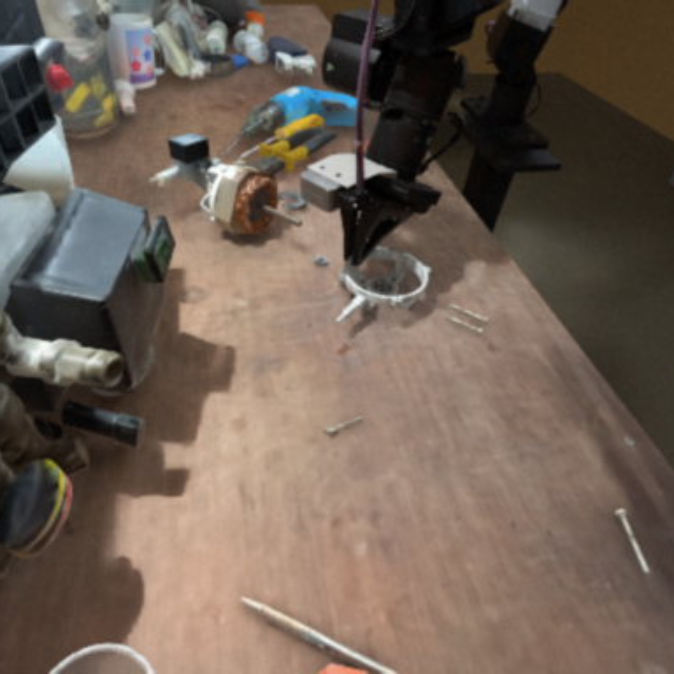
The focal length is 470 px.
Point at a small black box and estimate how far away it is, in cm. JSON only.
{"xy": [192, 153], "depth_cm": 55.4}
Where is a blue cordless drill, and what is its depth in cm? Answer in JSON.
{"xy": [323, 104], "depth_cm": 82.8}
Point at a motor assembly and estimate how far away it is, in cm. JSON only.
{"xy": [246, 211], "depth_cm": 54.4}
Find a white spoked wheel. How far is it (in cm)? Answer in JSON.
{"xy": [387, 288], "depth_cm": 51.1}
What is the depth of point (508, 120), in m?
0.763
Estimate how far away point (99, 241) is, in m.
0.325
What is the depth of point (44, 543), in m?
0.245
